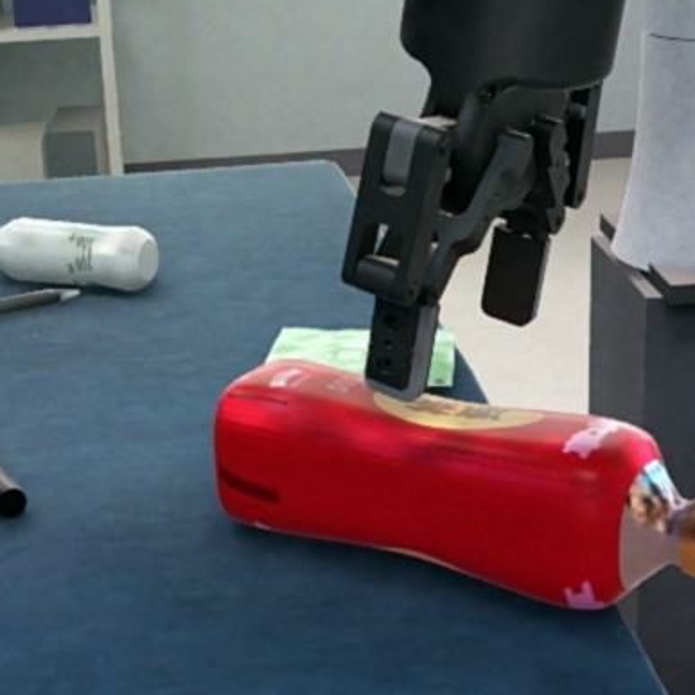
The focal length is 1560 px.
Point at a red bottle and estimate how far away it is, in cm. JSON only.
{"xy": [616, 509], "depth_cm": 54.6}
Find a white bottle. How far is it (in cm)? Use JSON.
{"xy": [38, 239], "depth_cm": 97.8}
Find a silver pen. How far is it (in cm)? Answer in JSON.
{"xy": [52, 297], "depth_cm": 95.1}
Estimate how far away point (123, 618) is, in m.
0.579
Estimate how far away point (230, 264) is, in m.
1.022
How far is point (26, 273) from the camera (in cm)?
98.8
